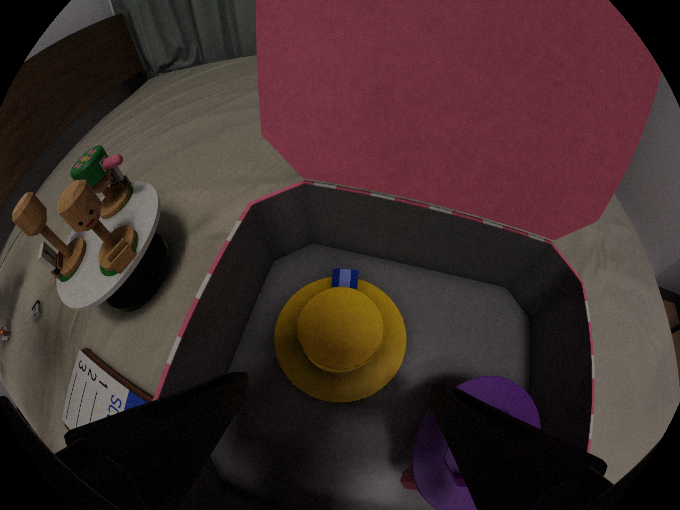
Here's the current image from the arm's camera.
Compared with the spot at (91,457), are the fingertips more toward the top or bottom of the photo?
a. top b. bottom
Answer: a
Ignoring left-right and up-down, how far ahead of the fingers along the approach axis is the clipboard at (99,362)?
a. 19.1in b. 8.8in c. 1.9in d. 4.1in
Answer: d
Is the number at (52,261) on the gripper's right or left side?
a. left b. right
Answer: a
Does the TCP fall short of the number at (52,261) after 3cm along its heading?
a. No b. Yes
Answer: b
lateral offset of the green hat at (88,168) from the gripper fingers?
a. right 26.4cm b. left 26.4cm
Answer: b
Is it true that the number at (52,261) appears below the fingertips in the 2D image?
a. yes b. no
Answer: b
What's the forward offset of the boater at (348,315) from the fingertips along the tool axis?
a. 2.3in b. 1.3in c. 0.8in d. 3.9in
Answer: a
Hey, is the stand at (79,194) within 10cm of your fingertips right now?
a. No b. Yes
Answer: a
